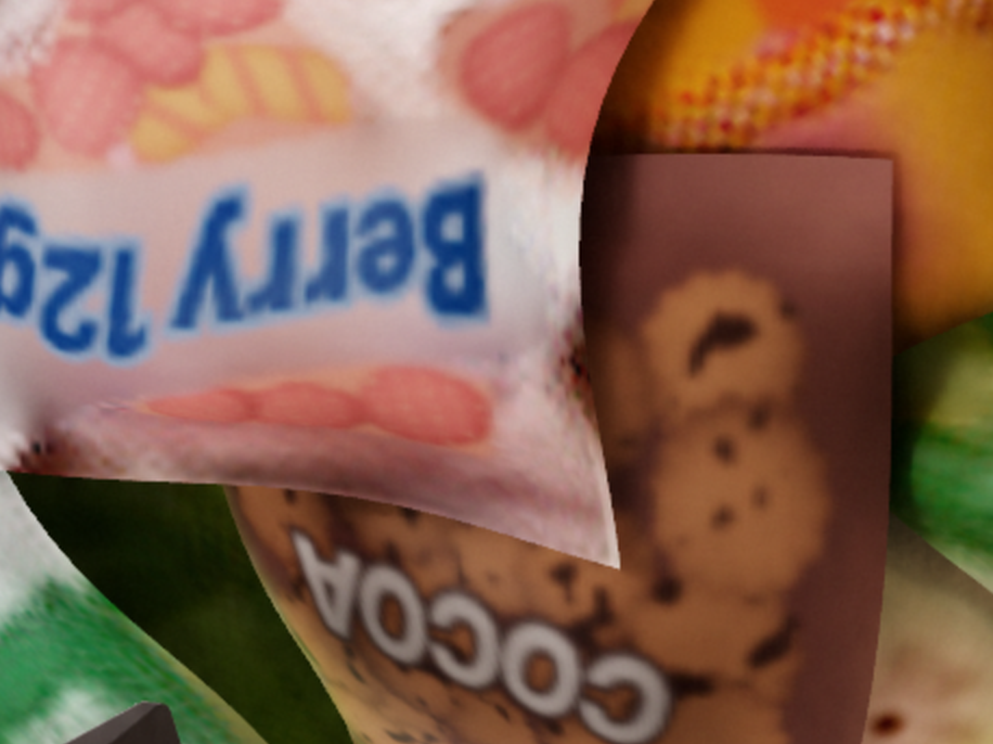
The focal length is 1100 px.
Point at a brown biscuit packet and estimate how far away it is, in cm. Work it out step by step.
Pixel: (777, 476)
Opposite edges: (241, 539), (884, 566)
Apparent size = √((884 − 241)² + (566 − 539)²) = 644 px
Real size ≈ 7.8 cm
Distance from the camera = focal length × real size / apparent size = 1100 × 7.8 / 644 = 13.3 cm
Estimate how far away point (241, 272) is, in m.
0.107
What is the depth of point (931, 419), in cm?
13.3
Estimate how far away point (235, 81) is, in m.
0.107
